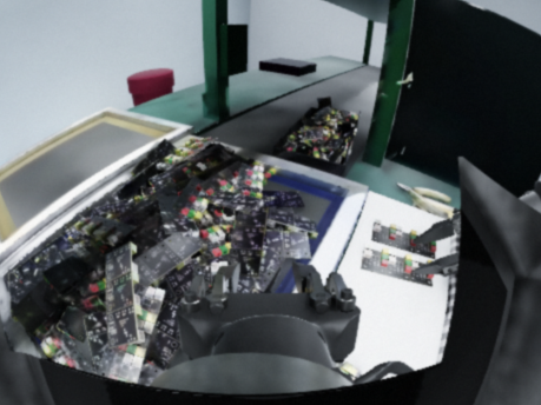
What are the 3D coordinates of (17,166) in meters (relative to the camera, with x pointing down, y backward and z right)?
(-0.100, -0.480, -0.693)

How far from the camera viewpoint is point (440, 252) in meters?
0.339

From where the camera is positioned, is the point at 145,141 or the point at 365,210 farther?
the point at 145,141

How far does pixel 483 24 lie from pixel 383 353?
56.6 cm

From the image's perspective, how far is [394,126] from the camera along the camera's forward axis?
0.518 m

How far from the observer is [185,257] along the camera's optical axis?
27.3 centimetres

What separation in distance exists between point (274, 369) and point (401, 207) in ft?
1.432

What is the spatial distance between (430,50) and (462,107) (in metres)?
0.131

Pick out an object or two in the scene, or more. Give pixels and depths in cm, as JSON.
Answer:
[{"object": "circuit strip", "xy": [250, 264], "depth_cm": 29.2}, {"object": "shallow rectangular tray", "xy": [17, 198], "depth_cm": 38.1}]

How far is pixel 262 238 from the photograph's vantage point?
319 millimetres

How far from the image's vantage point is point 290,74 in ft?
3.994

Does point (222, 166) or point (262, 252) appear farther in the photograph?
point (222, 166)

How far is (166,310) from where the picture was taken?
0.824ft

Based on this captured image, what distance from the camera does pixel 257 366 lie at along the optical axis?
45 mm

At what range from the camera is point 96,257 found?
0.272 metres

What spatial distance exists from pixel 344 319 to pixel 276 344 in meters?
0.051

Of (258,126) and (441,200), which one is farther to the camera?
(258,126)

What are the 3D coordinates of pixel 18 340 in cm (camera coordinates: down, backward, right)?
(16.6, -17.6, -29.5)
